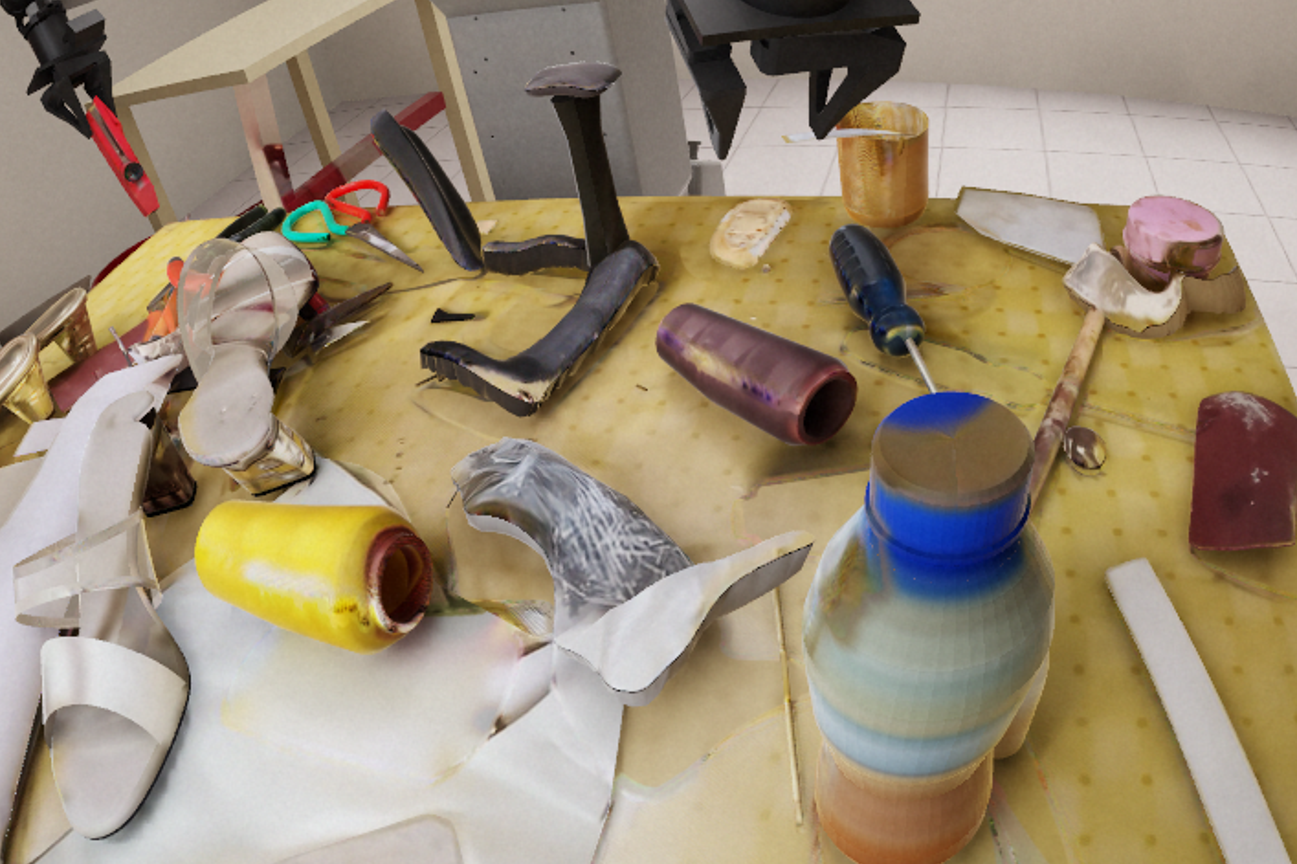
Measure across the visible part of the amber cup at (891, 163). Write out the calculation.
Real size ≈ 6.4 cm
Edges: (838, 165), (927, 163)
Size in pixels = √((927 - 838)² + (165 - 163)²) = 89 px
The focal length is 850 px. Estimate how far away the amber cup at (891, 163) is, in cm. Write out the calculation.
Distance from the camera = focal length × real size / size in pixels = 850 × 6.4 / 89 = 61.1 cm
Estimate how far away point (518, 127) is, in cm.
85.7
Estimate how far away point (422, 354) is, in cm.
51.0
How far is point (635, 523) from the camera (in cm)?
39.4
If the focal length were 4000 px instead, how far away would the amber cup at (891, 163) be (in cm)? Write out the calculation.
Distance from the camera = focal length × real size / size in pixels = 4000 × 6.4 / 89 = 287.6 cm
